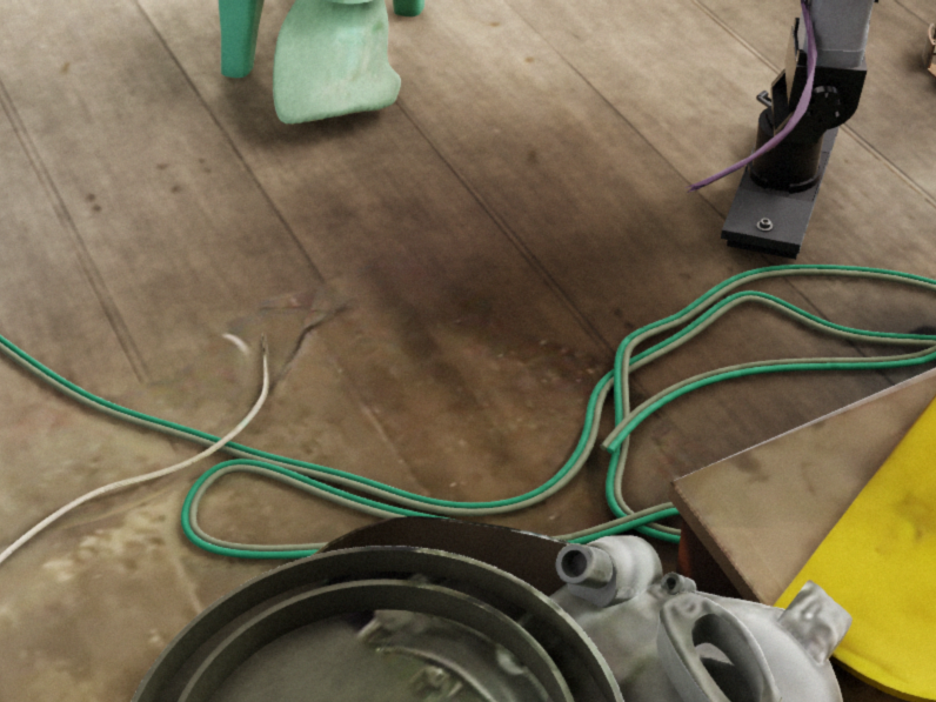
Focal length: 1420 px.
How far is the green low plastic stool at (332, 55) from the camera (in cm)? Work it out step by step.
True span ≈ 12.2 cm
Endpoints: (272, 65), (386, 47)
Span in pixels = √((386 − 272)² + (65 − 47)²) = 115 px
Distance from the camera = focal length × true span / span in pixels = 1420 × 12.2 / 115 = 150.6 cm
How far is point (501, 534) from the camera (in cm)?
95.2
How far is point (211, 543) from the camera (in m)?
1.150
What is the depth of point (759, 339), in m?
1.275
